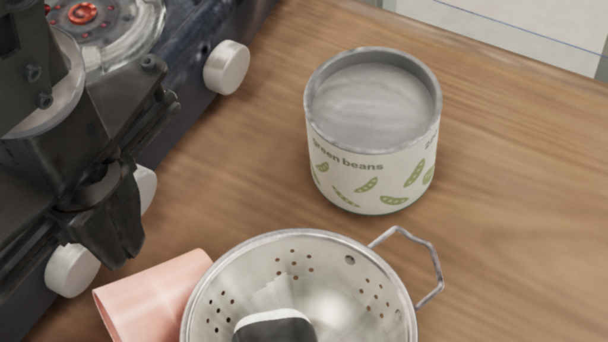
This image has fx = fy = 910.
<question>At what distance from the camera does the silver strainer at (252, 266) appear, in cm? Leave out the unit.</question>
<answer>40.7</answer>
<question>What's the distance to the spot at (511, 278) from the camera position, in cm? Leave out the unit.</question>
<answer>43.0</answer>
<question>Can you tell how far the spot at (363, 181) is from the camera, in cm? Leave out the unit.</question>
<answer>42.8</answer>
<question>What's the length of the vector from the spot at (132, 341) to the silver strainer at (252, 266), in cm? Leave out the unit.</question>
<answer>6.1</answer>
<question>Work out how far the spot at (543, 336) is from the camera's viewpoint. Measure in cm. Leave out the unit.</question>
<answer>41.2</answer>
